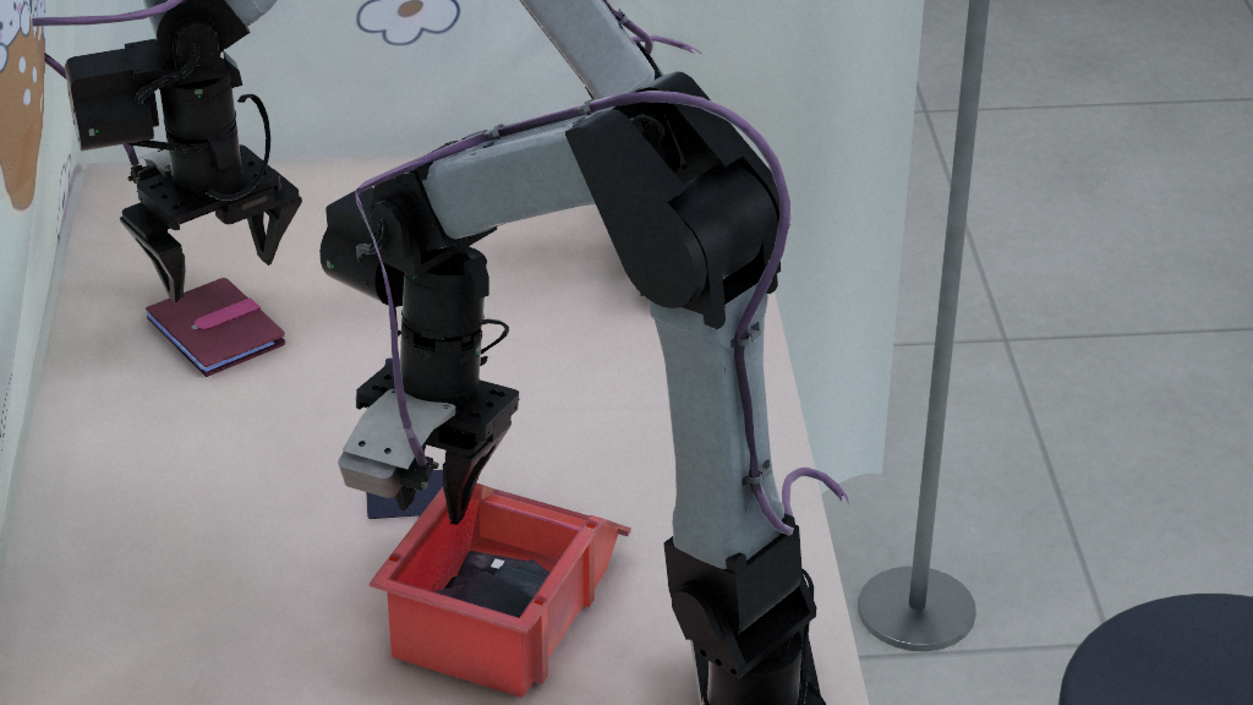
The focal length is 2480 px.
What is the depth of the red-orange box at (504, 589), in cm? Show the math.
Real size ≈ 15.0 cm
Endpoints: (391, 554), (578, 613)
Size in the image = √((578 − 391)² + (613 − 554)²) = 196 px
Depth = focal length × real size / size in the image = 2480 × 15.0 / 196 = 189.8 cm
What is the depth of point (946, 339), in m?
2.68
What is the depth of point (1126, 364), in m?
3.33
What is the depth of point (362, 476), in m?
1.70
